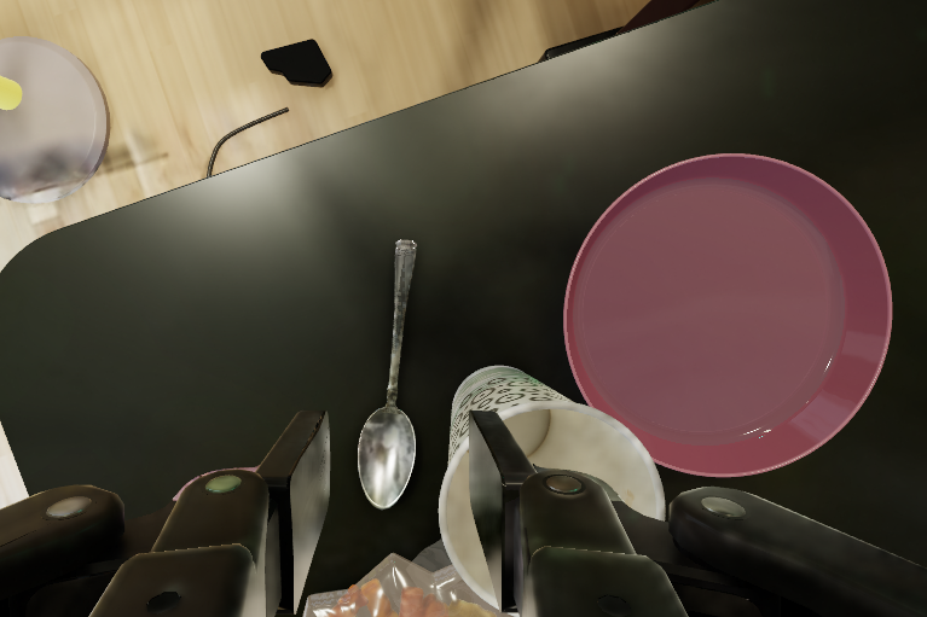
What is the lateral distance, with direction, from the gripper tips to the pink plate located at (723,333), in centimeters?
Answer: From here, 20cm to the right.
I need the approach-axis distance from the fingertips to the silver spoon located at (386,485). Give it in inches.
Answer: Something like 7in.
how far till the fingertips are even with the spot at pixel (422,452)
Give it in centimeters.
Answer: 19cm or so.
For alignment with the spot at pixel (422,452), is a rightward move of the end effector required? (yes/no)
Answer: Yes.
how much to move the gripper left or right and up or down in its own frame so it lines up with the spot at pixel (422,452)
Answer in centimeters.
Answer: Move 1cm to the right and 8cm down.
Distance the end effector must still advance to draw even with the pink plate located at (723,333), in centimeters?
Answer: The pink plate located at (723,333): 18cm.
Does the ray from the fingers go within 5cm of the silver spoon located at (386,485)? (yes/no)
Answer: No.
